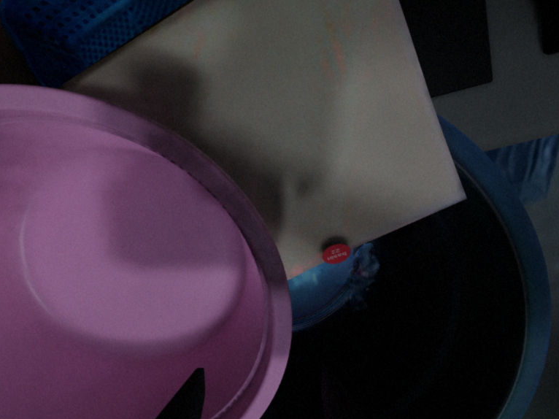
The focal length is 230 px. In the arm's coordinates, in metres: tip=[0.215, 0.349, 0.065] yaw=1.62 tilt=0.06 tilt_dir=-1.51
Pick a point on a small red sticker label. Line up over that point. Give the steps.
Small red sticker label: at (333, 255)
Where the gripper would land: (268, 316)
Error right in the image ≈ 0.051 m
Error up in the image ≈ 0.006 m
Image right, in the arm's axes = (cos(yaw), sin(yaw)) = (cos(1.62), sin(1.62)) = (-0.049, 0.999)
Image up, in the arm's axes = (-sin(yaw), cos(yaw)) = (-0.999, -0.049)
Move = error right · image right + error up · image up = 0.051 · (-0.049, 0.999) + 0.006 · (-0.999, -0.049) = (-0.008, 0.051) m
New position = tip + move = (0.215, 0.349) + (-0.008, 0.051) = (0.207, 0.400) m
Length of the move = √((-0.008)² + 0.051²) = 0.052 m
Lined up already (within 0.02 m)? 0.052 ≥ 0.02, so no
